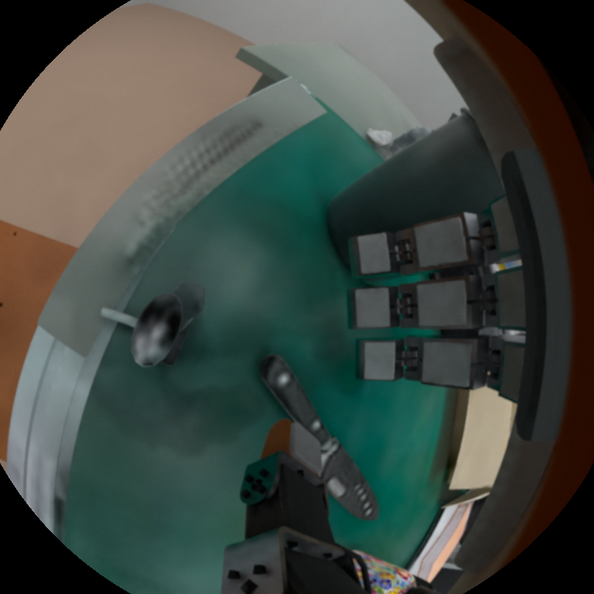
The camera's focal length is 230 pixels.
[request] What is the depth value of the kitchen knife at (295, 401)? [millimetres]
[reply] about 157 millimetres
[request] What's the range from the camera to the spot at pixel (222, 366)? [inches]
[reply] about 5.8 inches
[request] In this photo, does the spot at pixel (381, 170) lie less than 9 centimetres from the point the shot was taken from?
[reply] no
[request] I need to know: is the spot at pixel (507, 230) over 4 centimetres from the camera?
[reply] yes
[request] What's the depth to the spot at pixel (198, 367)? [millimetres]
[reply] about 138 millimetres
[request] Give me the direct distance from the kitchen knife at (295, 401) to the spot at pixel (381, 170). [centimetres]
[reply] about 20.9 centimetres
